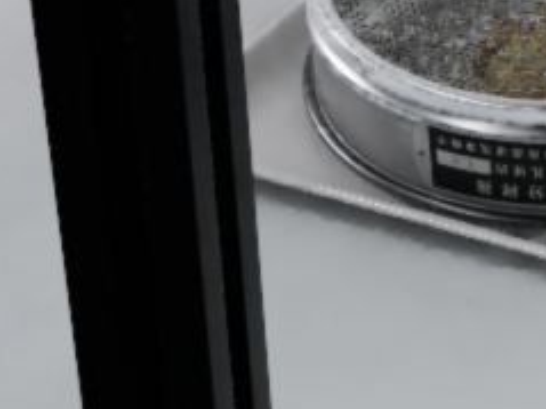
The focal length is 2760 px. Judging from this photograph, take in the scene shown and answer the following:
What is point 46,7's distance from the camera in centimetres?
51.9

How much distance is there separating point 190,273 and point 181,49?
0.166 ft

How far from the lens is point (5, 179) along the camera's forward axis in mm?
1029

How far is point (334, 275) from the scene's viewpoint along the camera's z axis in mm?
963

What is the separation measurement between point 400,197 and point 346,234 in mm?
24

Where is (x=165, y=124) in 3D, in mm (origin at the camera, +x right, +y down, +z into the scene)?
(-20, -15, 524)

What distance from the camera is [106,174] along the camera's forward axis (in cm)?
54.0

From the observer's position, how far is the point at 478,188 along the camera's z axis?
971mm

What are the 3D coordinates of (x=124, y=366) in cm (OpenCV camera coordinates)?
(-3.0, 3.3, 56.4)

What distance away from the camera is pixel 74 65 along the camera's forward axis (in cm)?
52.4

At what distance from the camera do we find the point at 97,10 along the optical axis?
522 millimetres

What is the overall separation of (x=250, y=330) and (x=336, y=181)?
1.433 ft

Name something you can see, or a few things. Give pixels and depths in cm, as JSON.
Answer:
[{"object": "silver sieve", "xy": [378, 129], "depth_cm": 98.9}]

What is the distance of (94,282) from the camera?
0.552 metres
